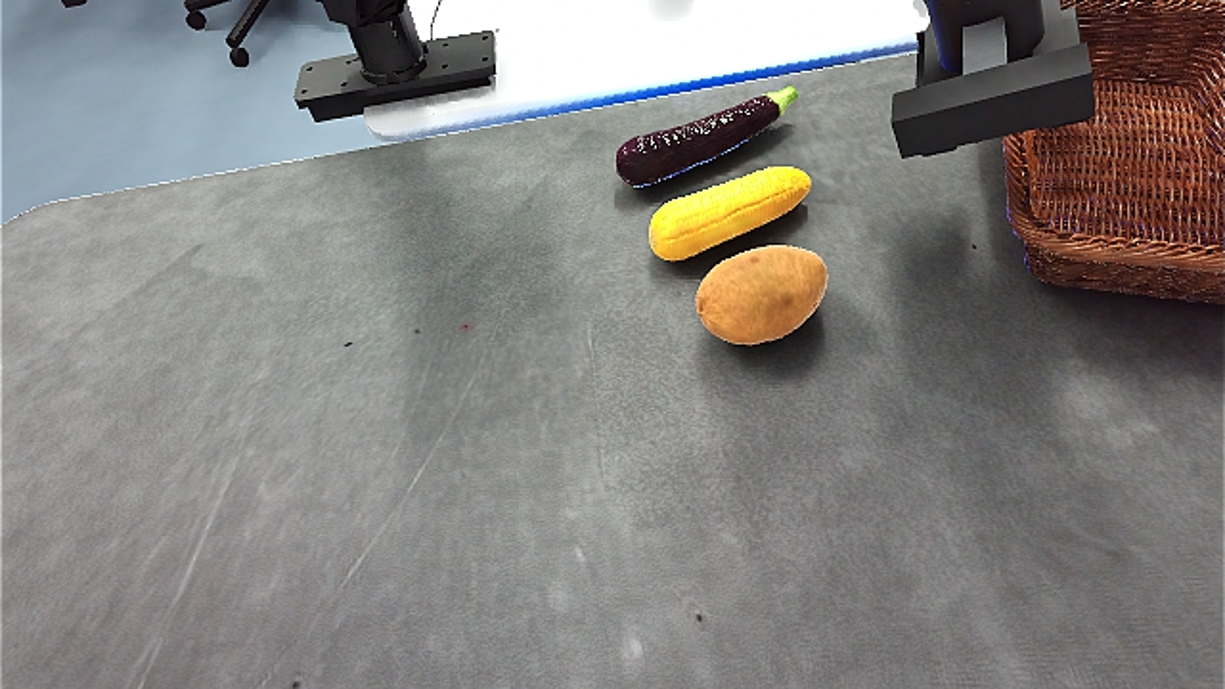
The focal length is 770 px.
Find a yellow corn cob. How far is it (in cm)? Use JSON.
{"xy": [672, 221], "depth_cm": 55.2}
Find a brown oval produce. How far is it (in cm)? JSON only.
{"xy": [735, 307], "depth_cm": 48.8}
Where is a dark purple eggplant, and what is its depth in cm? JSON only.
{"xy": [747, 119], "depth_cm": 63.2}
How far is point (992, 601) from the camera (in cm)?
40.1
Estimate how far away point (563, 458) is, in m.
0.49
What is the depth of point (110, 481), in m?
0.52
